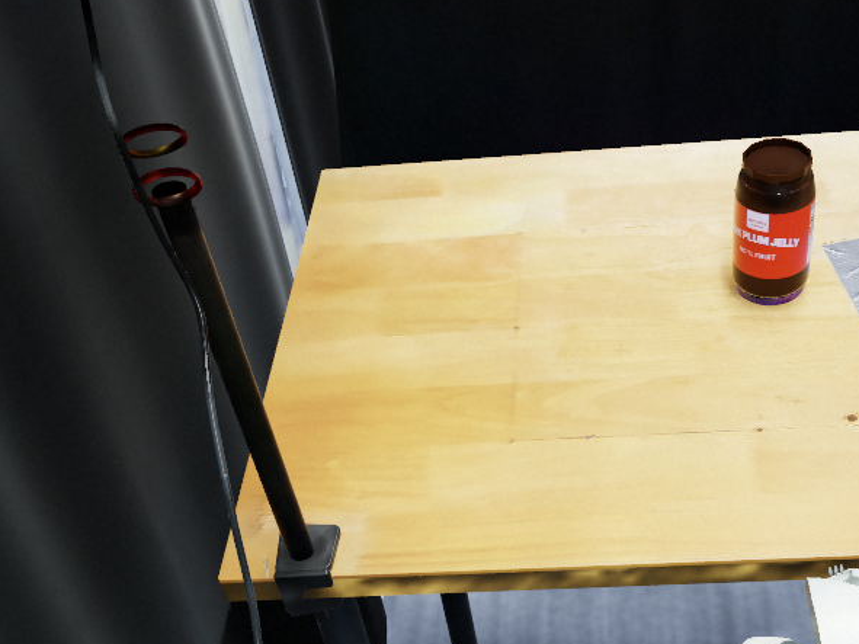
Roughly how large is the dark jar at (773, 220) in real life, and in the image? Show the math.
Actual size ≈ 14.0 cm
Opposite edges: (769, 297), (778, 138)
Apparent size = sqrt((778 - 769)^2 + (297 - 138)^2) = 159 px
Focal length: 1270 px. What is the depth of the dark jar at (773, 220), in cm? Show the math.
Depth = focal length * actual size / apparent size = 1270 * 14.0 / 159 = 111.8 cm
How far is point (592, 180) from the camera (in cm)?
135.4
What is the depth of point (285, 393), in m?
1.172
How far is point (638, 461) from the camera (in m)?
1.066
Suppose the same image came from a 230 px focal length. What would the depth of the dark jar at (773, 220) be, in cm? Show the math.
Depth = focal length * actual size / apparent size = 230 * 14.0 / 159 = 20.3 cm
